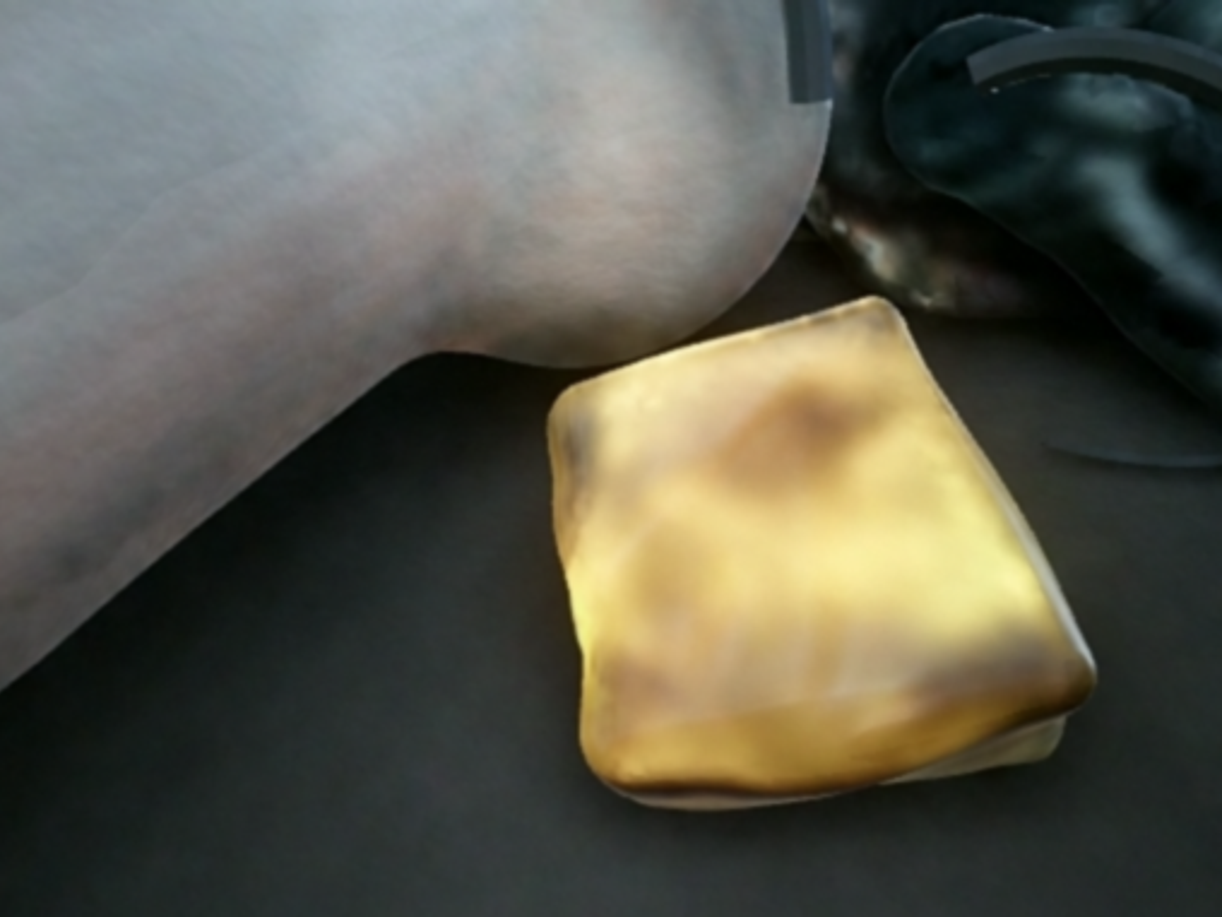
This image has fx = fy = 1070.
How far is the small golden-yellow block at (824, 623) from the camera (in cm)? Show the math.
Physical size ≈ 5.4 cm
Opposite edges: (775, 325), (852, 791)
Size in the image = √((852 - 775)² + (791 - 325)²) = 472 px
Distance = focal length · physical size / size in the image = 1070 · 5.4 / 472 = 12.2 cm
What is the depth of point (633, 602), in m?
0.120
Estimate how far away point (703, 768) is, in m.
0.112
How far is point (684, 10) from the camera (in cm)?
14.4
